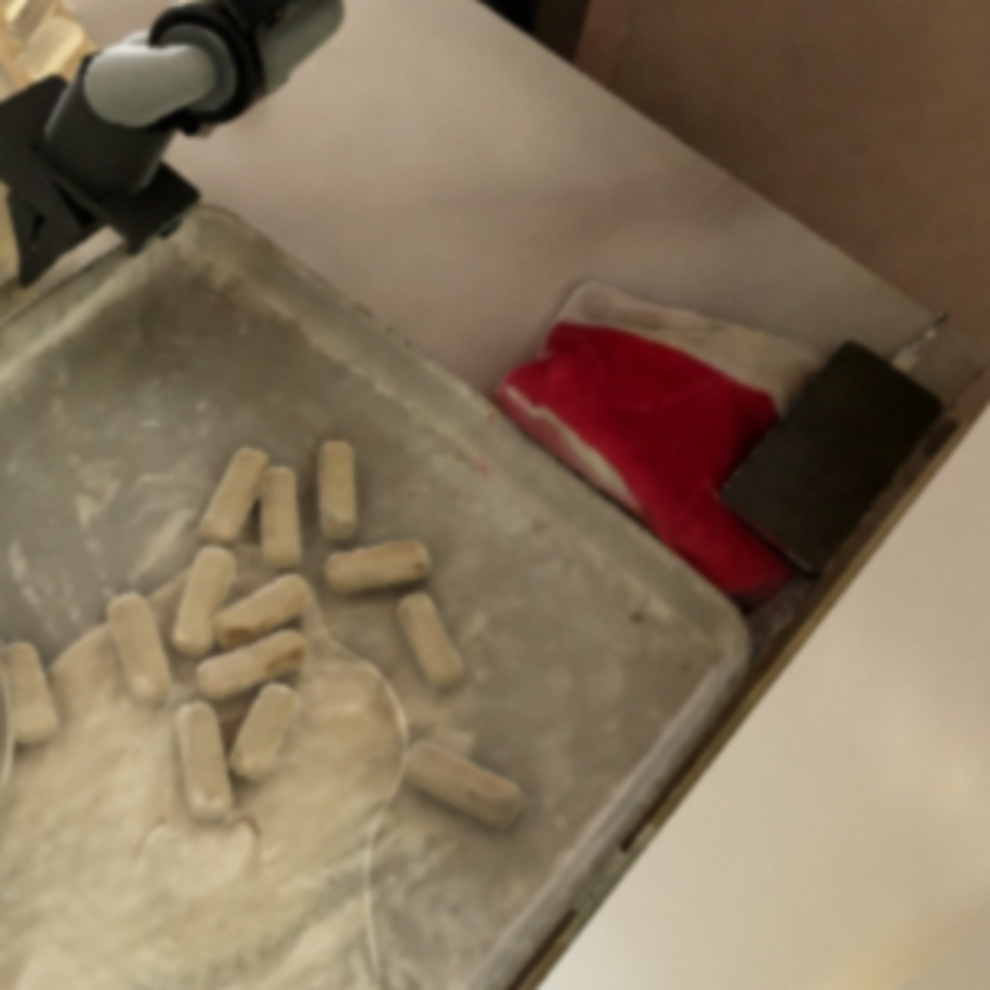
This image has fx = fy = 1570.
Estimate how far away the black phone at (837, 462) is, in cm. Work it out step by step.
True size ≈ 7.0 cm
Opposite edges: (779, 419), (879, 493)
Size in pixels = √((879 − 779)² + (493 − 419)²) = 124 px
Distance from the camera = focal length × true size / size in pixels = 1570 × 7.0 / 124 = 88.6 cm
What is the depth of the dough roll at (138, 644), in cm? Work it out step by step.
True size ≈ 5.6 cm
Opposite edges: (123, 597), (157, 700)
Size in pixels = √((157 − 123)² + (700 − 597)²) = 108 px
Distance from the camera = focal length × true size / size in pixels = 1570 × 5.6 / 108 = 81.4 cm
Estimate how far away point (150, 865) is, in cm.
73.9
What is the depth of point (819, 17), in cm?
156.2
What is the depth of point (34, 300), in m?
0.86
